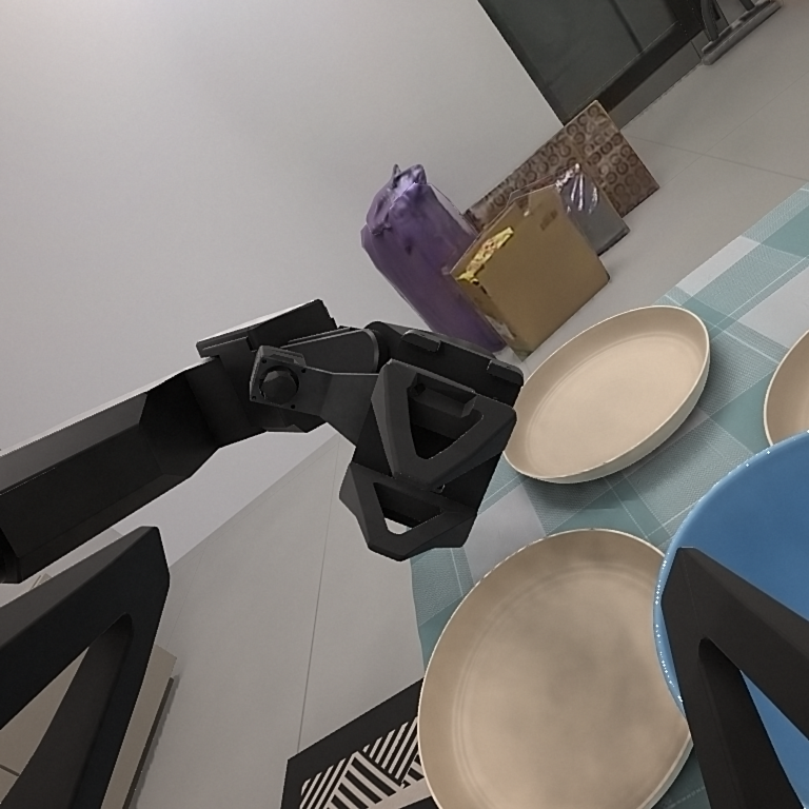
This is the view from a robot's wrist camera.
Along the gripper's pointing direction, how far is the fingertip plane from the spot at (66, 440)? 29.3cm
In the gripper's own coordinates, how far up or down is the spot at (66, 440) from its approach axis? down 17.7cm
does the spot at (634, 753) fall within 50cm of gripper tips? yes
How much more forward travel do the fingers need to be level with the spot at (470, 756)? 14.6cm
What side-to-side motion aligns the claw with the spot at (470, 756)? right 3.6cm
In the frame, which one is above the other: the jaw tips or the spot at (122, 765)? the jaw tips
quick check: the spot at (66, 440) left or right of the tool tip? left
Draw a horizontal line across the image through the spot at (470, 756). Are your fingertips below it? no
